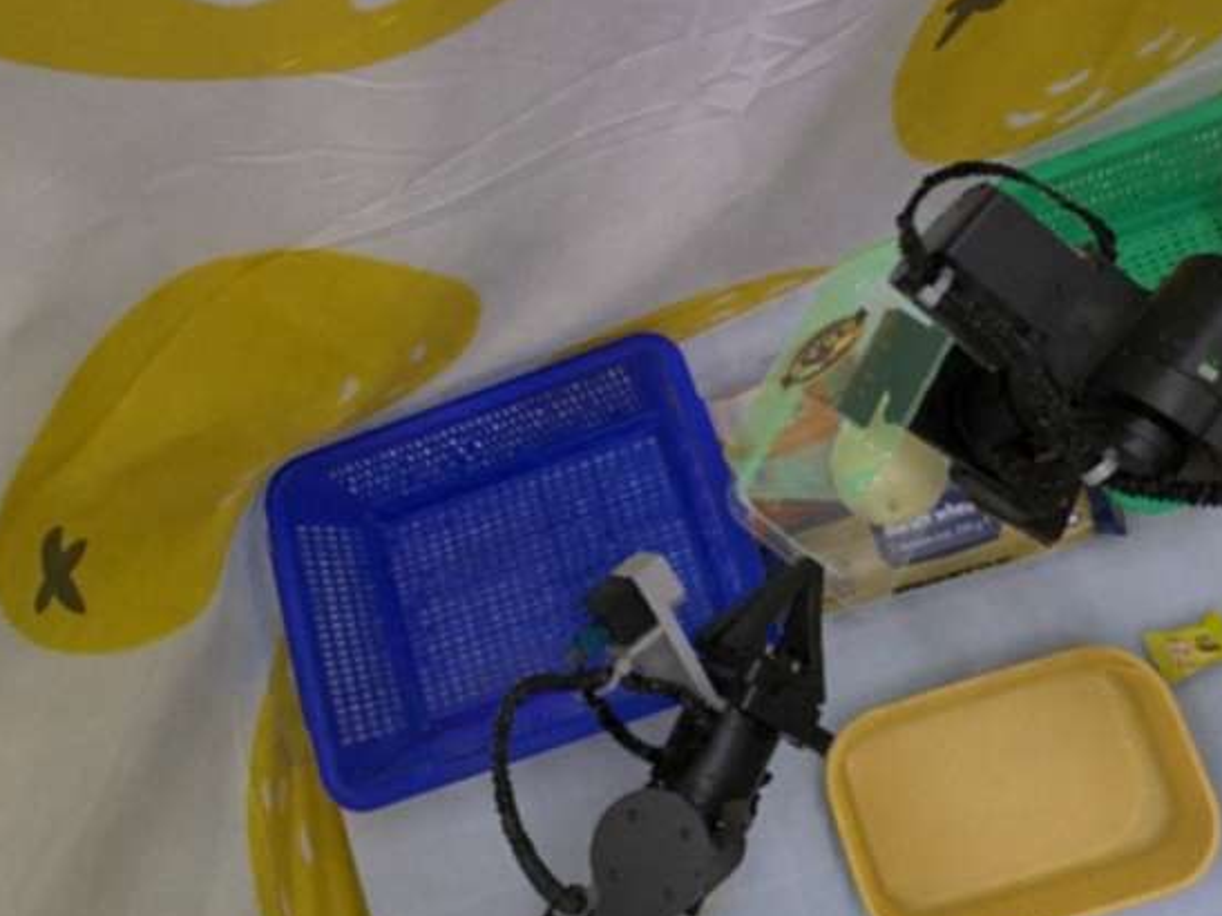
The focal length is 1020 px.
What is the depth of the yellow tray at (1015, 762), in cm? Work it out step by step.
Actual size ≈ 24.6 cm
Edges: (846, 854), (1197, 748)
Size in the image = √((1197 - 846)² + (854 - 748)²) = 367 px
Distance = focal length · actual size / size in the image = 1020 · 24.6 / 367 = 68.4 cm
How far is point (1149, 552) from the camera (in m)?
0.78
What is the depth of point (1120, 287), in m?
0.41
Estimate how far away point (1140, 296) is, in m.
0.41
